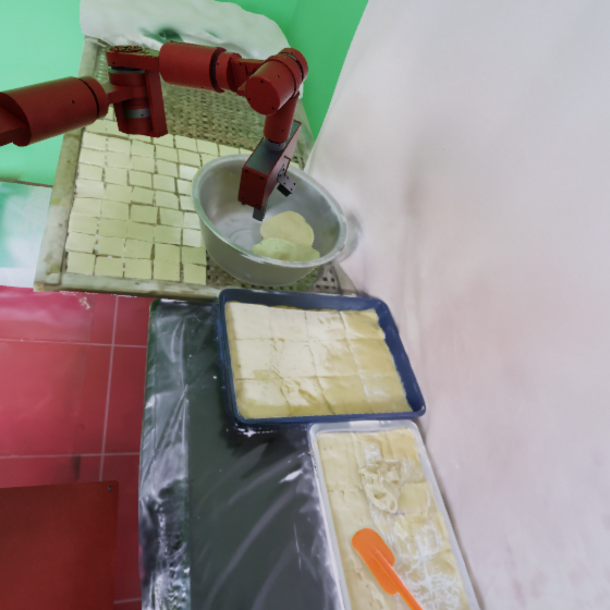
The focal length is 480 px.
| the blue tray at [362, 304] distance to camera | 93.8 cm |
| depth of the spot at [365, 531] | 66.1 cm |
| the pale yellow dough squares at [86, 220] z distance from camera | 86.4 cm |
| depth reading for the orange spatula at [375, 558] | 63.7 cm |
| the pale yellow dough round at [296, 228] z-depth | 100.9 cm |
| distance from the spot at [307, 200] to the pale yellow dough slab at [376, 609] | 72.2 cm |
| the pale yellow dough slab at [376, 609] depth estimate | 60.9 cm |
